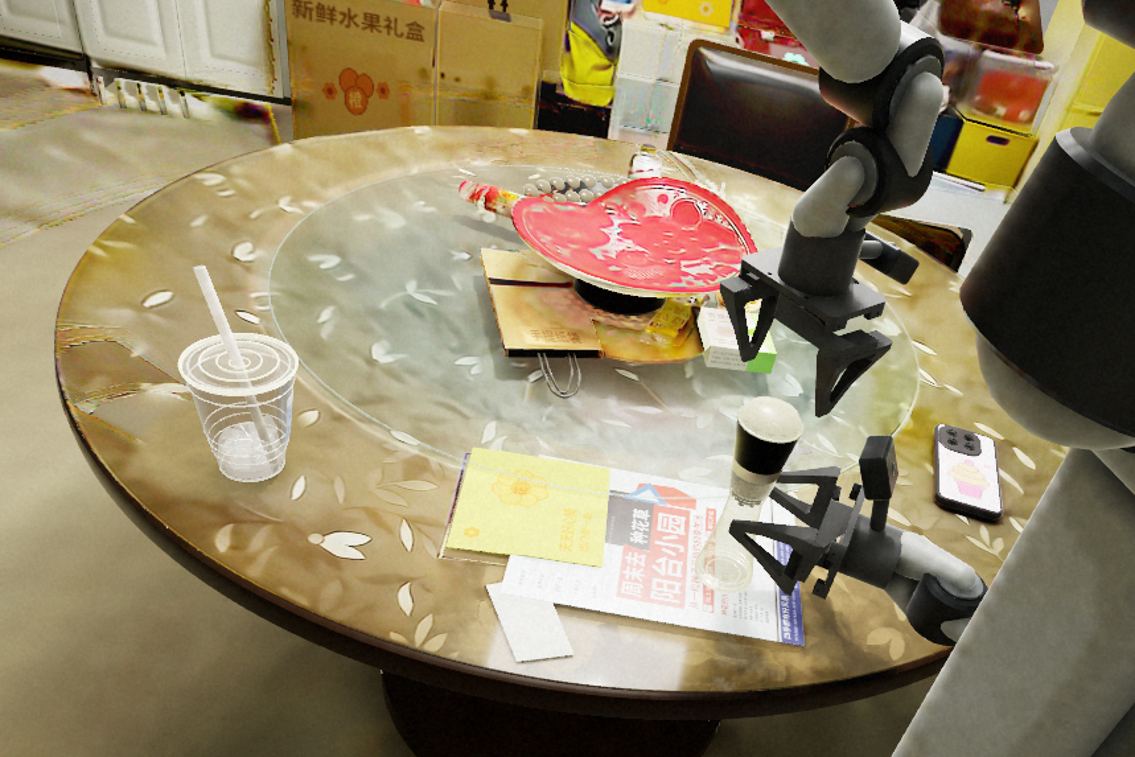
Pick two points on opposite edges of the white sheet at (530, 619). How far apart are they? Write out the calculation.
Physical span ≈ 5.0 cm
Opposite edges: (504, 630), (554, 610)
Span in pixels = √((554 − 504)² + (630 − 610)²) = 54 px
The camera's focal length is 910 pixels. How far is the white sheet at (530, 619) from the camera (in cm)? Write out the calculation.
Distance = focal length × physical span ÷ span in pixels = 910 × 5.0 ÷ 54 = 84.3 cm
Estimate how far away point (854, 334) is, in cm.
68.7
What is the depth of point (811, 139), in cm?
199.4
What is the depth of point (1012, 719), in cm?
45.4
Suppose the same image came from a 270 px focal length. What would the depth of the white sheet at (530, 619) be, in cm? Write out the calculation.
Distance = focal length × physical span ÷ span in pixels = 270 × 5.0 ÷ 54 = 25.0 cm
